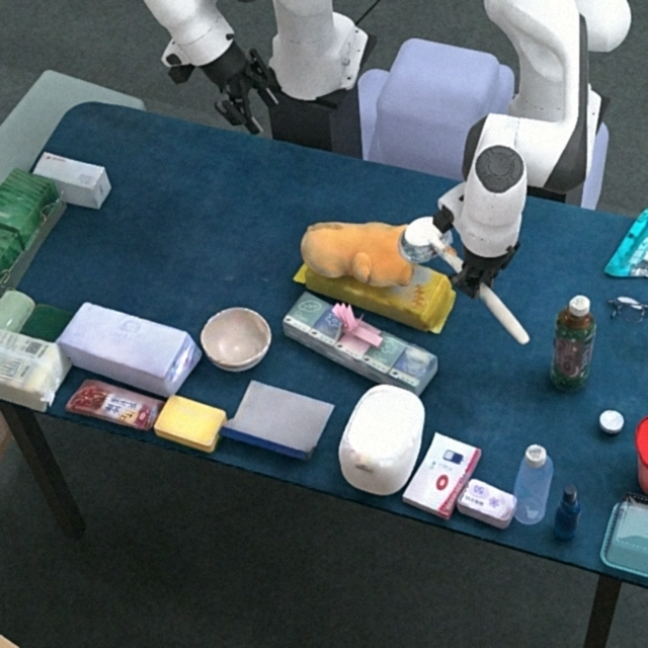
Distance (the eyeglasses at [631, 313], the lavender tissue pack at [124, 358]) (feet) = 3
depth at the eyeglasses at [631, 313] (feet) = 8
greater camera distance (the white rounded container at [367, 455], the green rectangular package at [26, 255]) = green rectangular package
